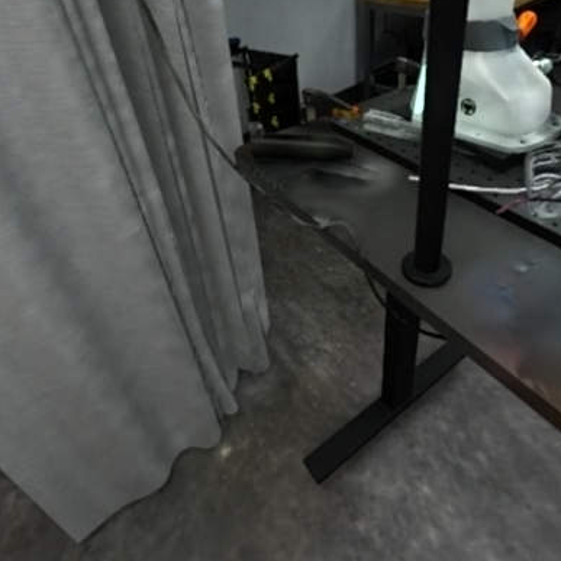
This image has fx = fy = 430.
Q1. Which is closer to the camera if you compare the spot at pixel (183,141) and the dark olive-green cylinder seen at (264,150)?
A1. dark olive-green cylinder seen at (264,150)

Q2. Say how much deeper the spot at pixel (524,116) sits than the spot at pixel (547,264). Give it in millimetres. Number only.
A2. 71

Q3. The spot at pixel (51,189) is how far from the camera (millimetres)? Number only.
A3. 759

